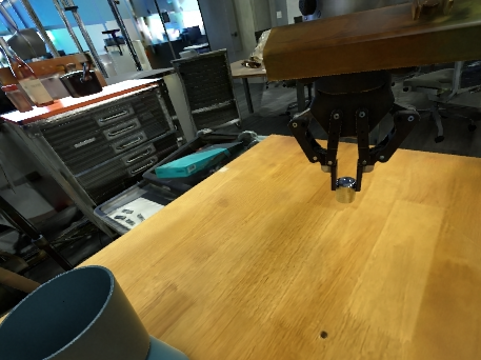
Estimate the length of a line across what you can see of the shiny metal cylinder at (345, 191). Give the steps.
True span ~ 3.6 cm
Edge pixels: (345, 176), (345, 203)
Span in pixels = 203 - 176 = 27 px
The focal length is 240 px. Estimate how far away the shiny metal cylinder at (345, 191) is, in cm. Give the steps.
Depth = focal length * true span / span in pixels = 240 * 3.6 / 27 = 32.0 cm
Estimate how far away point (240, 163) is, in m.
0.682
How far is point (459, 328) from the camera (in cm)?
26.7
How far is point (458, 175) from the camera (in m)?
0.483
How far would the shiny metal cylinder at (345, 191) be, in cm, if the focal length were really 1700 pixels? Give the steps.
Depth = focal length * true span / span in pixels = 1700 * 3.6 / 27 = 226.7 cm
